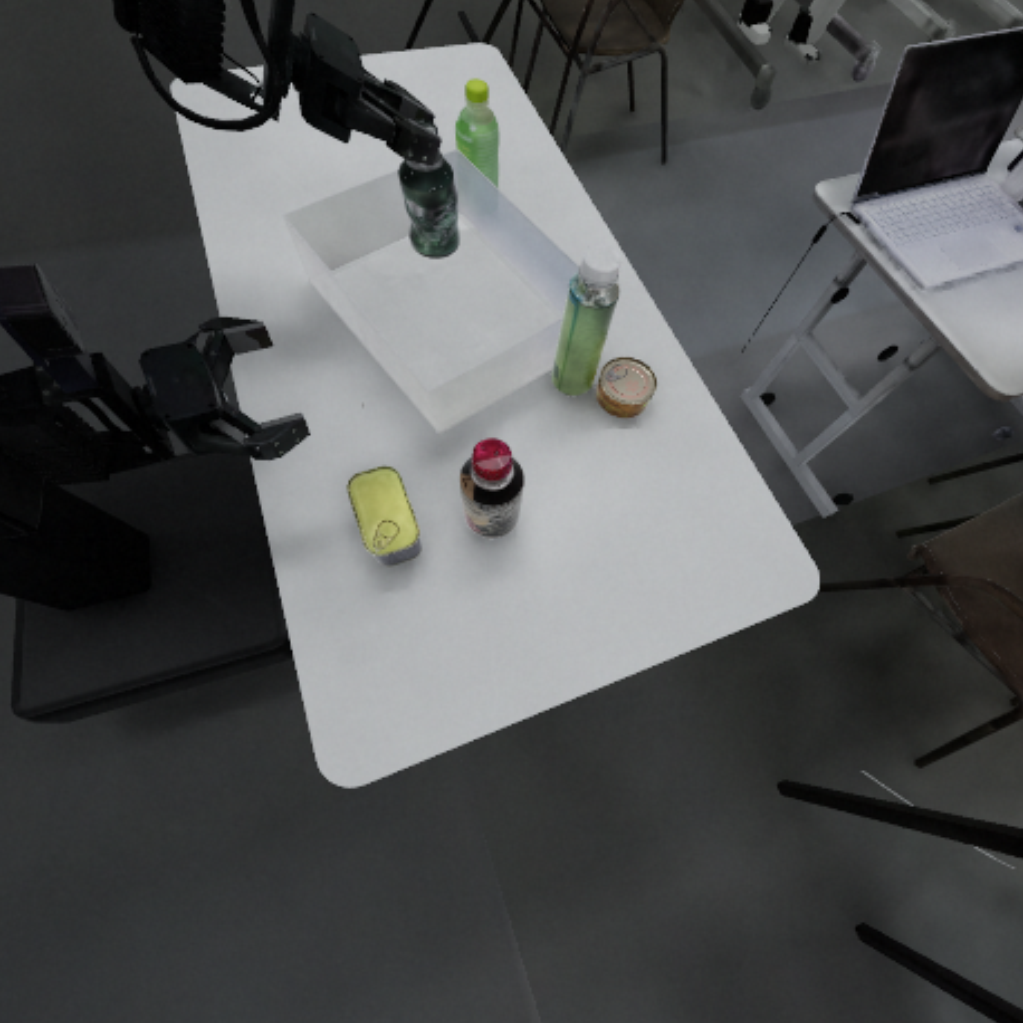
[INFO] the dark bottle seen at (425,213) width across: 0.06 meters
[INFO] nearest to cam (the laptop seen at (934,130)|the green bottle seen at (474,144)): the green bottle
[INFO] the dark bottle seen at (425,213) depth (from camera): 0.55 meters
